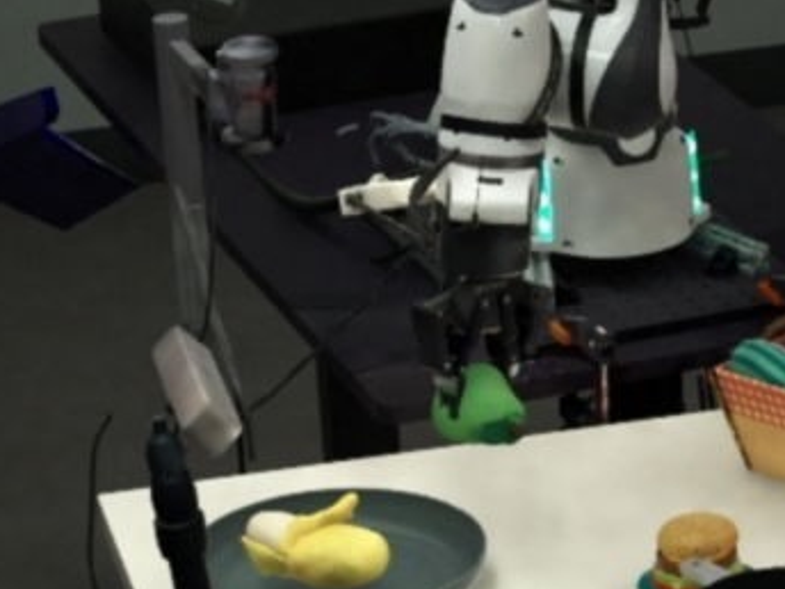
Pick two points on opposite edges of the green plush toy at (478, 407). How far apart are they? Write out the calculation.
Actual span ≈ 6.9 cm
Opposite edges: (478, 363), (478, 445)
Span in pixels = 445 − 363 = 82 px
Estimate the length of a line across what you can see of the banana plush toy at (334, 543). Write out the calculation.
Actual span ≈ 10.8 cm
Opposite edges: (253, 561), (380, 534)
Span in pixels = √((380 − 253)² + (561 − 534)²) = 130 px
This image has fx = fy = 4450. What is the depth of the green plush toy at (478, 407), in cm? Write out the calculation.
Distance from the camera = focal length × actual span / span in pixels = 4450 × 6.9 / 82 = 374.5 cm
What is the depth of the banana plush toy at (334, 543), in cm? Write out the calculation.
Distance from the camera = focal length × actual span / span in pixels = 4450 × 10.8 / 130 = 369.7 cm
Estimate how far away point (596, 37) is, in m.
3.63
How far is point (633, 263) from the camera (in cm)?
418.2
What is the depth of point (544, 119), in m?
3.67
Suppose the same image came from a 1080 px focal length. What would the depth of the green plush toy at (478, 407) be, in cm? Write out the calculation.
Distance from the camera = focal length × actual span / span in pixels = 1080 × 6.9 / 82 = 90.9 cm
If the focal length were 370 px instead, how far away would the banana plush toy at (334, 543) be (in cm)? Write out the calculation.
Distance from the camera = focal length × actual span / span in pixels = 370 × 10.8 / 130 = 30.7 cm
